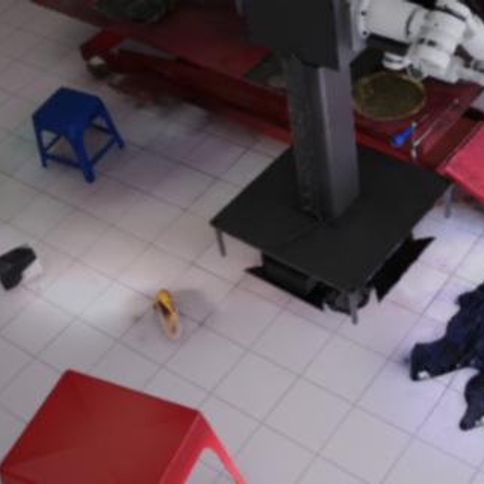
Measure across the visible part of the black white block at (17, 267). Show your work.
True span ~ 12.0 cm
Edge pixels: (9, 251), (24, 281)
Apparent span = sqrt((24 - 9)**2 + (281 - 251)**2) = 34 px
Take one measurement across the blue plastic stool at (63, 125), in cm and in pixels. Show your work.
True span ~ 30.7 cm
Edge pixels: (43, 104), (98, 160)
Apparent span = sqrt((98 - 43)**2 + (160 - 104)**2) = 78 px
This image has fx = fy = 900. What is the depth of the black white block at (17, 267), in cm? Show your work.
Depth = focal length * true span / apparent span = 900 * 12.0 / 34 = 317.6 cm
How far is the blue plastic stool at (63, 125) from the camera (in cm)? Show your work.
Depth = focal length * true span / apparent span = 900 * 30.7 / 78 = 354.2 cm
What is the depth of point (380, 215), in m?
2.821
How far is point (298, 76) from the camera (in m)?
2.494
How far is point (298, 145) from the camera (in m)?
2.701
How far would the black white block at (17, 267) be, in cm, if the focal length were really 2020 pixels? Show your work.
Depth = focal length * true span / apparent span = 2020 * 12.0 / 34 = 712.9 cm
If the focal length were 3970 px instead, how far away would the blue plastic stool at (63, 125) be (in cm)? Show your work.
Depth = focal length * true span / apparent span = 3970 * 30.7 / 78 = 1562.6 cm
